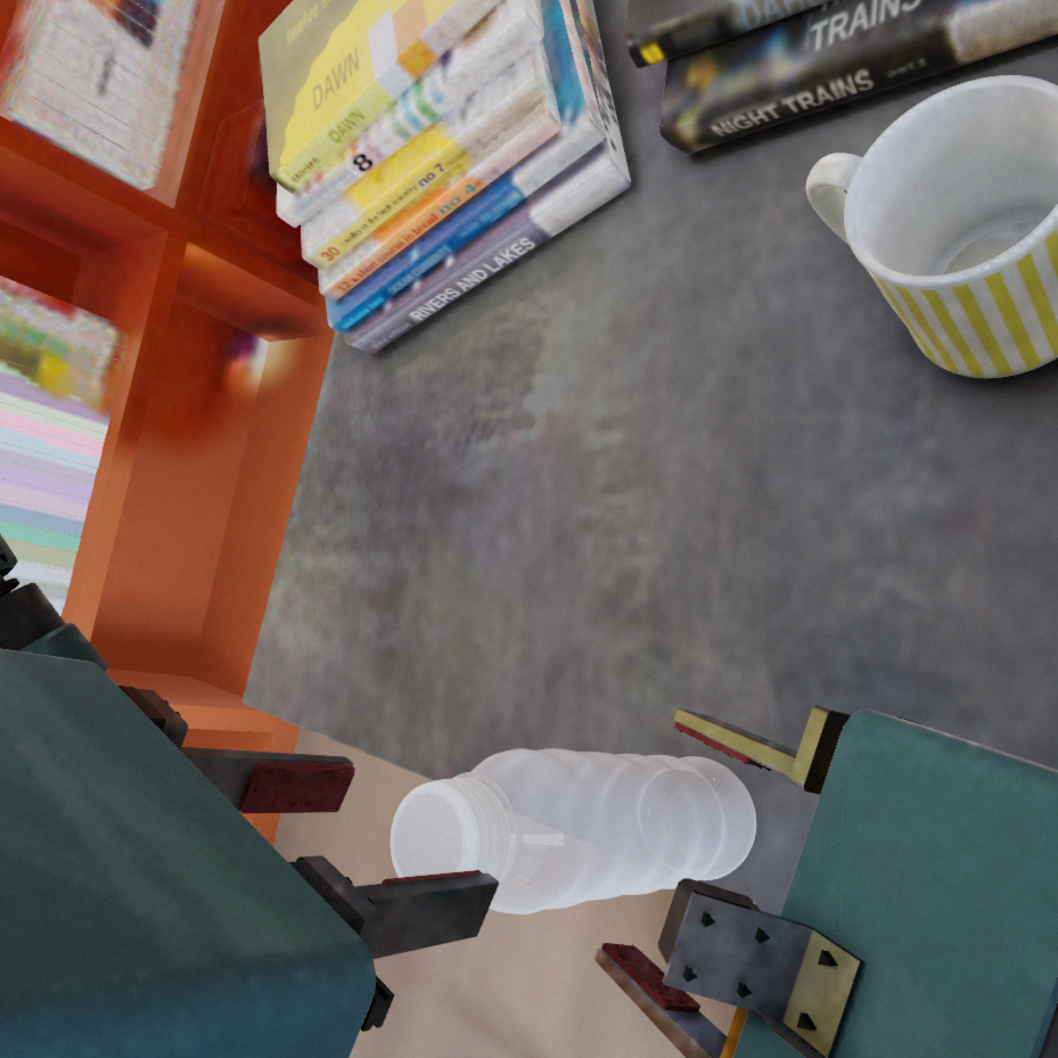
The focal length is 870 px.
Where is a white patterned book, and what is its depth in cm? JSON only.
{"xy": [465, 75], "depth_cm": 52.6}
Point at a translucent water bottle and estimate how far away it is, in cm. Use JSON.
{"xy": [603, 853], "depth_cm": 30.9}
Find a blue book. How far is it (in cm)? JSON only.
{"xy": [582, 111], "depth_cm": 51.9}
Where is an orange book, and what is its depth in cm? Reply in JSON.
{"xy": [453, 188], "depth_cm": 55.9}
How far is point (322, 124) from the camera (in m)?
0.569
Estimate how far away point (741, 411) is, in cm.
45.7
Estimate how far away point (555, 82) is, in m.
0.539
